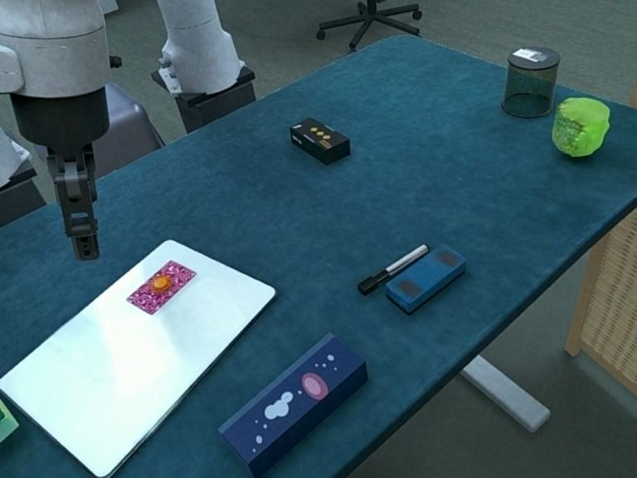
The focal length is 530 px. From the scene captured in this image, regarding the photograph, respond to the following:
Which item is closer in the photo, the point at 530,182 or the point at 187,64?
the point at 530,182

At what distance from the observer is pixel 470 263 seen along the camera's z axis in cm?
70.5

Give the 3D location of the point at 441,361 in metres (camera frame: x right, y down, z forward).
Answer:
(0.141, 0.140, 0.603)

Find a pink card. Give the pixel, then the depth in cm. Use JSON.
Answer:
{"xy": [145, 304], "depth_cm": 71.8}

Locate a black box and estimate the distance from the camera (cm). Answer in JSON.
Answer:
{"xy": [332, 149], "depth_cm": 89.5}

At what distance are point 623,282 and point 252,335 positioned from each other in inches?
34.79

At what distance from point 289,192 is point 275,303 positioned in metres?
0.235

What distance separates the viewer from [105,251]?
0.822m

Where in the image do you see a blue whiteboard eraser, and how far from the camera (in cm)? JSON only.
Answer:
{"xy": [438, 271], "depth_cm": 67.1}

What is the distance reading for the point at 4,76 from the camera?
39.9cm

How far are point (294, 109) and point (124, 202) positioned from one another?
38.3 cm

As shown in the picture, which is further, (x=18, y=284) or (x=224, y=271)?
(x=18, y=284)

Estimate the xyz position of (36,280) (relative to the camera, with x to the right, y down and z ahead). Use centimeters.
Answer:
(-42.4, 6.2, 79.6)

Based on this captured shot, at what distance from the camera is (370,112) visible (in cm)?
102.3

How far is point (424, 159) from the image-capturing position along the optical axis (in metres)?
0.888

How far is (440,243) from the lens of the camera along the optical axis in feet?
2.428

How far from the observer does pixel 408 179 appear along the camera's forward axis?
854mm

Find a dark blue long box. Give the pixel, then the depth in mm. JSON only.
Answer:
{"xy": [284, 426], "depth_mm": 529}

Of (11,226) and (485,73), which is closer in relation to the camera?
(11,226)

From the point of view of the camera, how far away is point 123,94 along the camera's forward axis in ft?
3.817

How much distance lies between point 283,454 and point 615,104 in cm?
82.1
